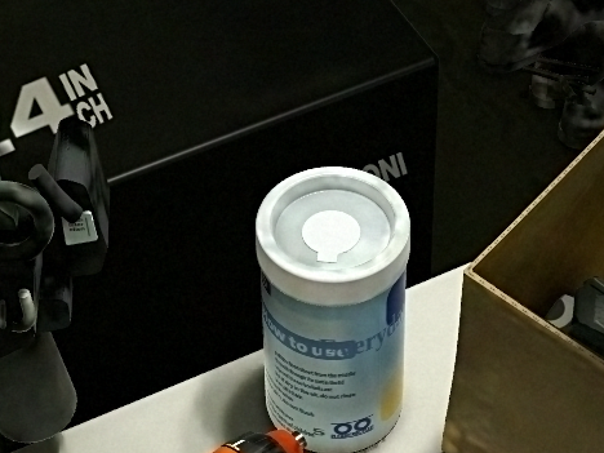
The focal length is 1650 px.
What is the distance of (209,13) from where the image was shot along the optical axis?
7.175 ft

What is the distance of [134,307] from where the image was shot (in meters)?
2.172

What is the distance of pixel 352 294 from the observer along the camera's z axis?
1.132 meters

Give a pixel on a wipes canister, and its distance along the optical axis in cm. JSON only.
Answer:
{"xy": [354, 399], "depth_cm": 122.4}

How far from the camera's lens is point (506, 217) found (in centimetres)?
260.0

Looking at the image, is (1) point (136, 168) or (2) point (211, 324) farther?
(2) point (211, 324)

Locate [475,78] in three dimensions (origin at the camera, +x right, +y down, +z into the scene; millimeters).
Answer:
(296, -253, 2815)

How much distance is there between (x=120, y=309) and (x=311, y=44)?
16.79 inches

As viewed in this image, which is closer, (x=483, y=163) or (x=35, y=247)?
(x=35, y=247)

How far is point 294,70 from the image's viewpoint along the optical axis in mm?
2109

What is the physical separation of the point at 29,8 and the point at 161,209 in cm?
36.0

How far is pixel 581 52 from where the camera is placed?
2785mm

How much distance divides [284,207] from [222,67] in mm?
963

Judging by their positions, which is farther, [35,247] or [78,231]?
[78,231]

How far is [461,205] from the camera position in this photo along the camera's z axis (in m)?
2.618

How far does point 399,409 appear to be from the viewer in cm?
128.8

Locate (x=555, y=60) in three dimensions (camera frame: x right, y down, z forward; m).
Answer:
(0.411, -0.270, 2.680)

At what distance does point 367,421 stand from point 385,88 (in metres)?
0.914
